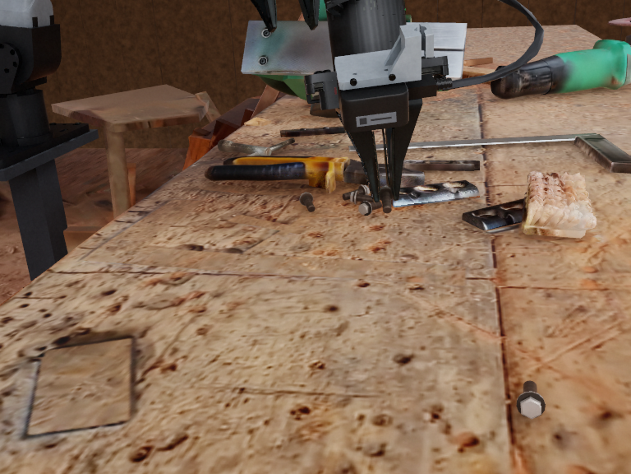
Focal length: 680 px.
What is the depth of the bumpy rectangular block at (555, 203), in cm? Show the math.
Real size ≈ 5.6 cm
Endpoints: (523, 201), (591, 206)
Size in the image = √((591 − 523)² + (206 − 201)²) = 68 px
Distance from the camera = focal length × real size ÷ size in the image = 680 × 5.6 ÷ 68 = 56.0 cm
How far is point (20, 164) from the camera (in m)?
0.787
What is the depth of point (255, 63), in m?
0.995
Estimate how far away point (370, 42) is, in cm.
47.8
